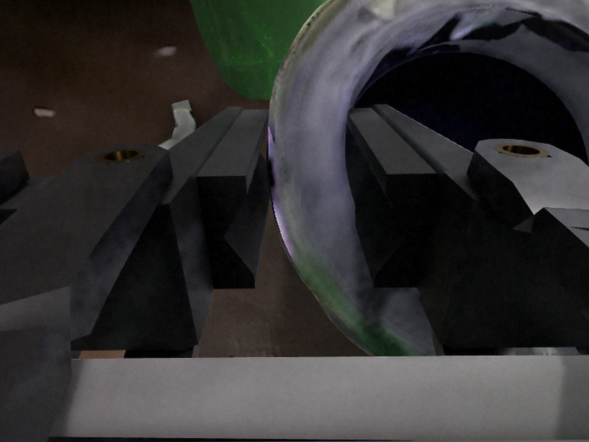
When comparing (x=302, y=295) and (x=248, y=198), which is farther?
(x=302, y=295)

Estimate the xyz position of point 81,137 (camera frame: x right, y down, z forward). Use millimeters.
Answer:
(-148, -58, 243)

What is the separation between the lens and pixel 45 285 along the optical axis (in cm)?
2.1

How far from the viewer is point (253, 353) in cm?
22.6

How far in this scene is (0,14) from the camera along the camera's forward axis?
0.253 meters

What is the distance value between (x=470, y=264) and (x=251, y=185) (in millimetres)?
52

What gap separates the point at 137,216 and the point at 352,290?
57mm

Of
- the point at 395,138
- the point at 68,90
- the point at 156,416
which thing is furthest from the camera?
the point at 68,90

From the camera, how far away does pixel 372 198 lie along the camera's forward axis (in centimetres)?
7.7

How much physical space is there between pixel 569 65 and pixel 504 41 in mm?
18

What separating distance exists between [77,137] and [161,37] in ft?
0.300

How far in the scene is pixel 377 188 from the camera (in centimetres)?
7.7

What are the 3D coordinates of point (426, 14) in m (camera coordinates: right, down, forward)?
(0.034, -0.053, 0.089)

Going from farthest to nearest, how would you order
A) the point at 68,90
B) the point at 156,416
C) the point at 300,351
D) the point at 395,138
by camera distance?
the point at 68,90, the point at 300,351, the point at 395,138, the point at 156,416

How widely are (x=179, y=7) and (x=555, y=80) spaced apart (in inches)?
9.62

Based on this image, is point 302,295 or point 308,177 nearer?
point 308,177

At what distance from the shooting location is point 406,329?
79mm

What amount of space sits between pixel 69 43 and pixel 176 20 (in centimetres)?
7.8

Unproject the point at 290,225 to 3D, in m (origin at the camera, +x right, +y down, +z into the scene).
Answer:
(-0.001, 0.001, 0.078)

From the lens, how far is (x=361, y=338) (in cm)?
7.7

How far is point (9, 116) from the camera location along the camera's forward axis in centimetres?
24.6

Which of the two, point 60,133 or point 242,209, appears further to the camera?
point 60,133

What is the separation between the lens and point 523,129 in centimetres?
13.8
